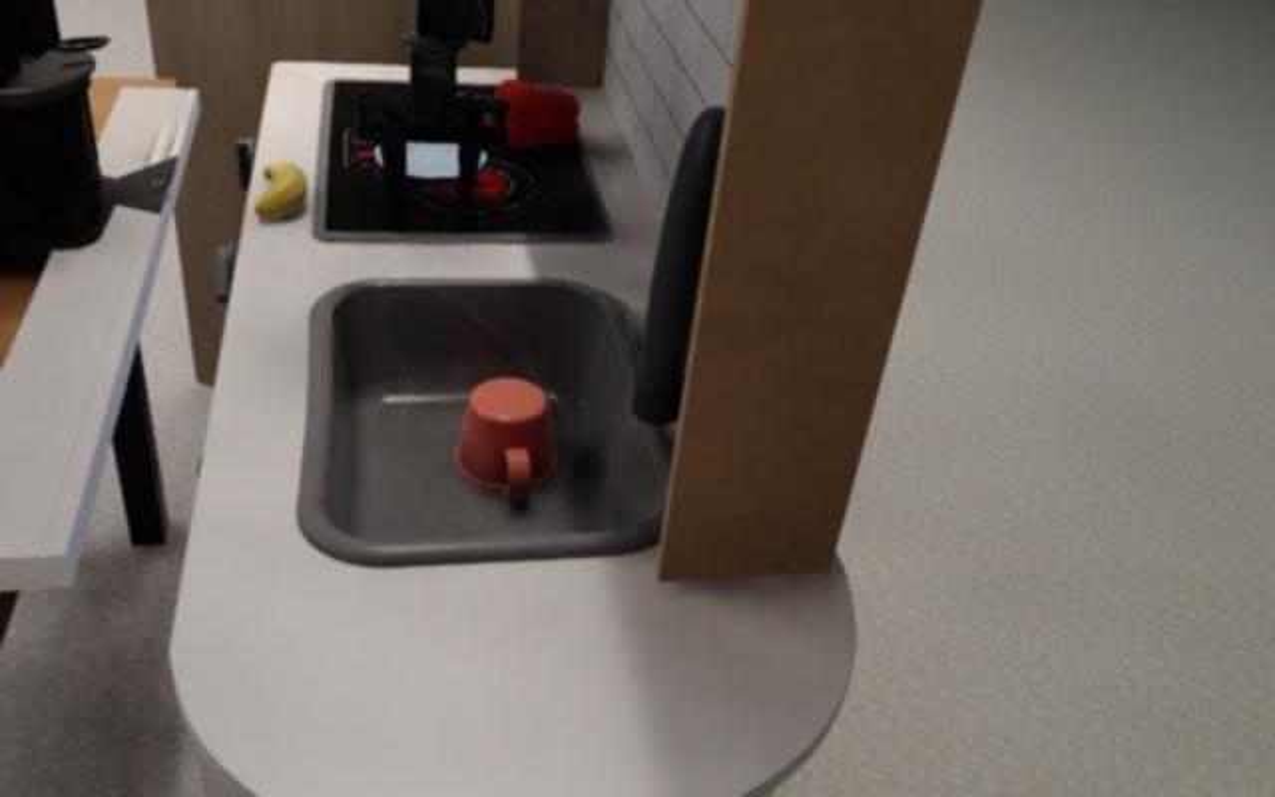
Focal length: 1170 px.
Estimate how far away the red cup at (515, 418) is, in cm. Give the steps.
Real size ≈ 6.2 cm
Opposite edges: (498, 487), (525, 381)
Size in pixels = √((525 - 498)² + (487 - 381)²) = 109 px
Distance from the camera = focal length × real size / size in pixels = 1170 × 6.2 / 109 = 66.6 cm
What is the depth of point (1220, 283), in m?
2.103
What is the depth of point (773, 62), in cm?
38.6
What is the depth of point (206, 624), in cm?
46.9
